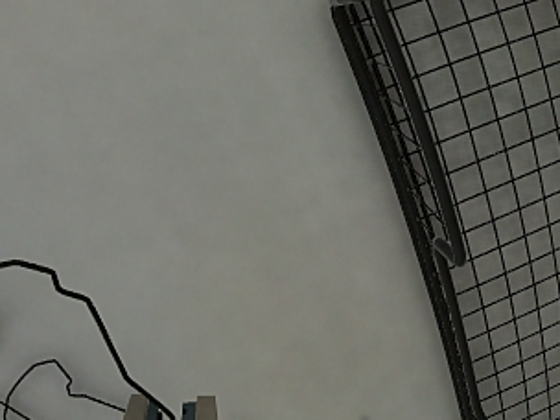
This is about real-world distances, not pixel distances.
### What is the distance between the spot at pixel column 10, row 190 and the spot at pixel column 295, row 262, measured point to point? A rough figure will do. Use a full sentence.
Measured point to point, the spot at pixel column 10, row 190 and the spot at pixel column 295, row 262 are 4 inches apart.

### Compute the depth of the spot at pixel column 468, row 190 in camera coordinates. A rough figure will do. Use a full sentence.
The camera is separated from the spot at pixel column 468, row 190 by 8 inches.

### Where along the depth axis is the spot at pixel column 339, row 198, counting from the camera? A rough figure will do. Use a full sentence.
The estimated depth of the spot at pixel column 339, row 198 from the camera is 8 inches.

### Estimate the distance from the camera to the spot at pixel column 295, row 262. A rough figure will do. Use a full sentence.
The camera is separated from the spot at pixel column 295, row 262 by 9 inches.

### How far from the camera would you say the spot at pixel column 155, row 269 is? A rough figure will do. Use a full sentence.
The depth of the spot at pixel column 155, row 269 is 8 inches.

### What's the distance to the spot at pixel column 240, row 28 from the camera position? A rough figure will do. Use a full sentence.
Along the camera's viewing axis, the spot at pixel column 240, row 28 is 7 inches out.

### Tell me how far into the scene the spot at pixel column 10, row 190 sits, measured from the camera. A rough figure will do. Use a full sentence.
Along the camera's viewing axis, the spot at pixel column 10, row 190 is 8 inches out.

